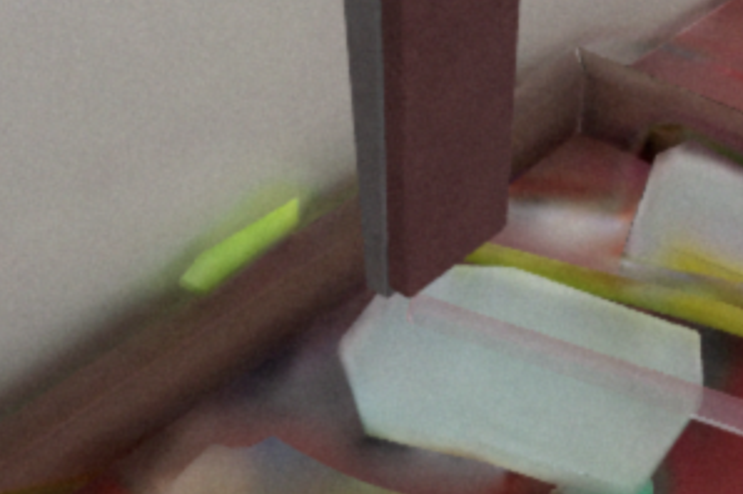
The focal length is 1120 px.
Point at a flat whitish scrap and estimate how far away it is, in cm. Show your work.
Position in the image: (450, 400)
Endpoints: (339, 345), (650, 478)
Apparent size = √((650 − 339)² + (478 − 345)²) = 338 px
Physical size ≈ 7.2 cm
Depth = focal length × physical size ÷ apparent size = 1120 × 7.2 ÷ 338 = 23.9 cm
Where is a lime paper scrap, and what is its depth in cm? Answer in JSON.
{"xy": [245, 245], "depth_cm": 26.2}
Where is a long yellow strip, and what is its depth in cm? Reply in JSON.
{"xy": [694, 305], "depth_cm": 25.6}
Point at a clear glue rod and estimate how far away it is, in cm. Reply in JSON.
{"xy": [701, 405], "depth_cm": 22.6}
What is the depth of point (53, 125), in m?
0.216
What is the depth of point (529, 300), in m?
0.265
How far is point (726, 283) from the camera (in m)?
0.256
